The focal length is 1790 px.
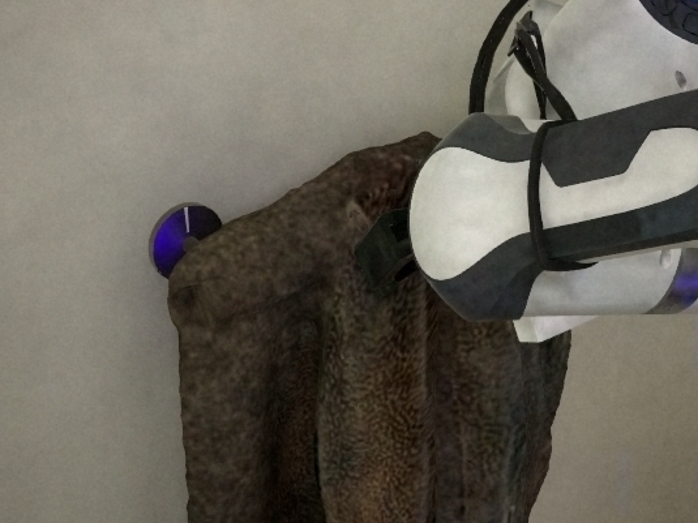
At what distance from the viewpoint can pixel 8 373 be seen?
1176 millimetres

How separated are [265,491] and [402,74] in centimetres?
31.1

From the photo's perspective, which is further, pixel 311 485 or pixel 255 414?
pixel 311 485

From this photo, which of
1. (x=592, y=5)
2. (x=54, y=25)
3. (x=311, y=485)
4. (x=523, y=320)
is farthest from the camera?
(x=311, y=485)

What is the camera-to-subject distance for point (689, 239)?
2.379 ft

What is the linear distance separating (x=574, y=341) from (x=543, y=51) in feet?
2.010

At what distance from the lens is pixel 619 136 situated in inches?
29.38

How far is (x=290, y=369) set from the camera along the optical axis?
1.207 m

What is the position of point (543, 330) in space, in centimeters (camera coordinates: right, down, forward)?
(10.6, 3.8, 97.6)

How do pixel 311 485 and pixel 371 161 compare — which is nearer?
pixel 371 161

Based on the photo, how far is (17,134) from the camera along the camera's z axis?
111.7 cm

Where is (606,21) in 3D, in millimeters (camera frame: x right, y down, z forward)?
(125, -117, 871)

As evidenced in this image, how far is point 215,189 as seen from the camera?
4.005 ft

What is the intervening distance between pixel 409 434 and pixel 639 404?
0.449 meters

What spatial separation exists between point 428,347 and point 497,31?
0.269m

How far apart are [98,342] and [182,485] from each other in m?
0.146

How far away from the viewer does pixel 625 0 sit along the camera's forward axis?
2.818 feet

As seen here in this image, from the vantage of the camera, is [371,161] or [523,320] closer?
[523,320]

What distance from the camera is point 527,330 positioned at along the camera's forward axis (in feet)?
3.213

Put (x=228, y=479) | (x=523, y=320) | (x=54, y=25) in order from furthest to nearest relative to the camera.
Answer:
(x=228, y=479)
(x=54, y=25)
(x=523, y=320)

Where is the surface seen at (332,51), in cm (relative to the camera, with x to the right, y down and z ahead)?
(-1.2, -14.5, 123.7)

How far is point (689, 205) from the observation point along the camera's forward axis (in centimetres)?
71.0

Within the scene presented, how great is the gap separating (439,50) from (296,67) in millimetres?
123
